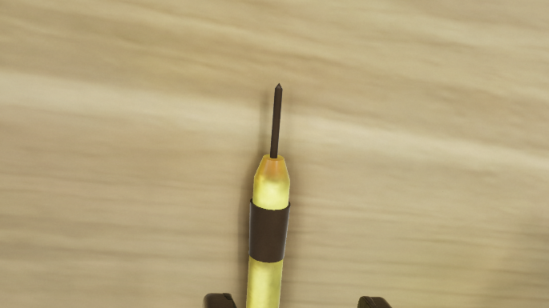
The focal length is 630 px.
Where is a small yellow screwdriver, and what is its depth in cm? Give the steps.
Position in the image: (266, 194)
Opposite edges: (249, 238), (286, 240)
Span in pixels = sqrt((286 - 249)^2 + (240 - 238)^2) = 37 px
Real span: about 1.3 cm
Depth = focal length * real span / span in pixels = 630 * 1.3 / 37 = 22.1 cm
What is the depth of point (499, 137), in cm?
21.2
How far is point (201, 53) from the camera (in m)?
0.198
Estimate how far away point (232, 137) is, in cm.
20.9
